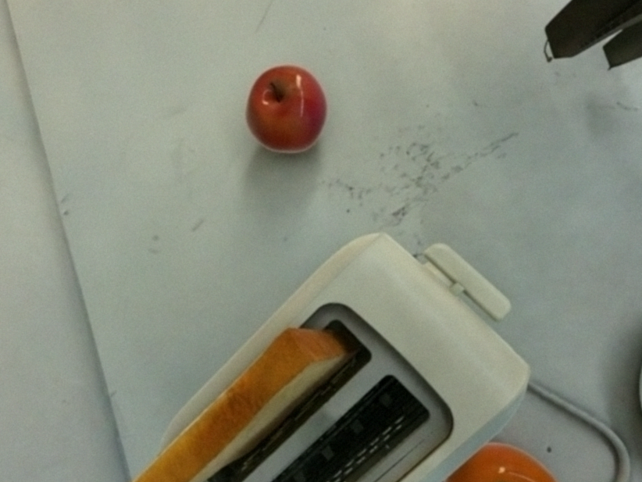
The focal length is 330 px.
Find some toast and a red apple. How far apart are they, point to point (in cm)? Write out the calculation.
Toast: pixel (258, 388), depth ~ 14.5 cm
Red apple: pixel (291, 92), depth ~ 29.5 cm
Gap in the image plane ~ 20.5 cm
Depth gap = 29.5 - 14.5 = 15.0 cm
Distance = sqrt(gap in the image plane**2 + depth gap**2) = sqrt(20.5**2 + 15.0**2) = 25.4 cm
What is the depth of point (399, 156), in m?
0.339
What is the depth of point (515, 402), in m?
0.163
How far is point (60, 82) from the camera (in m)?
0.461
